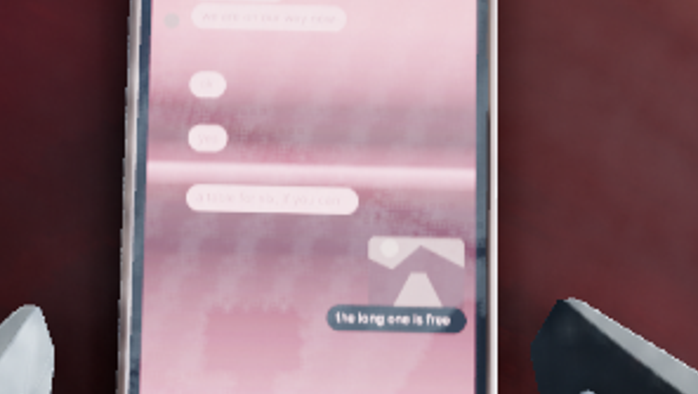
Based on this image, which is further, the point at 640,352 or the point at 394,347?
the point at 394,347

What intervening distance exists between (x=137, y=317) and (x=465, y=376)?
0.067 meters

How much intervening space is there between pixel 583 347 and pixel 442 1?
0.075 m

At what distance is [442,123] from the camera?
0.127m

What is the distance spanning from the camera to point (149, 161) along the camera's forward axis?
0.112m

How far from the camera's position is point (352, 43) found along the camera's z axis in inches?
4.95

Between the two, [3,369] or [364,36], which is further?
[364,36]

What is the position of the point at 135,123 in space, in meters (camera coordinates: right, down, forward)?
(-0.044, -0.015, 0.113)

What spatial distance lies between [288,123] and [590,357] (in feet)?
0.223

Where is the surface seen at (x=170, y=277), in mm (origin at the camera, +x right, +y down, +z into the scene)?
(-36, 16, 109)

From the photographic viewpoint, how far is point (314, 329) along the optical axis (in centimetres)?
11.3

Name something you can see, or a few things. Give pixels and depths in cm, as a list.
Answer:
- smartphone [373, 286]: 11.8 cm

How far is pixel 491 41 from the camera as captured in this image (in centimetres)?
13.1

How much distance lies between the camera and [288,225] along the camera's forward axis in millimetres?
116

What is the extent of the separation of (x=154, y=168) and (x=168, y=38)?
27mm

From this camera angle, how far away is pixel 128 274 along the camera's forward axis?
0.107m

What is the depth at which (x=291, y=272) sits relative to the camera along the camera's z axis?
114mm
